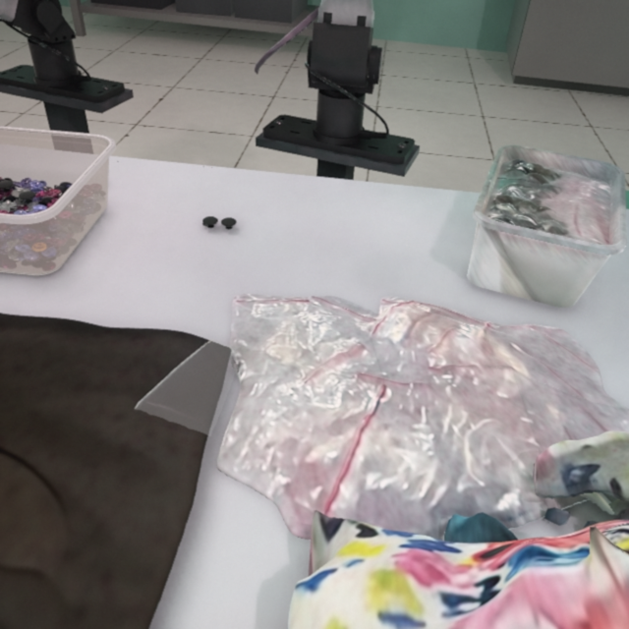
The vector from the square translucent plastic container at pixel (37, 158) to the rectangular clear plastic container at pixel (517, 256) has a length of 0.507 meters.
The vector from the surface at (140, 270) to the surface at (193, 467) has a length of 0.253 meters.
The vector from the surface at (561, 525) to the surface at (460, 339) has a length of 0.159 meters.
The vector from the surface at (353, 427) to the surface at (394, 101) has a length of 1.704 meters.
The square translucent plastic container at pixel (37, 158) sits 0.642 meters from the camera.
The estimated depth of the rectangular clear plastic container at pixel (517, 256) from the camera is 0.527 meters.
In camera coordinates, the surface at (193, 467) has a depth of 0.373 meters.
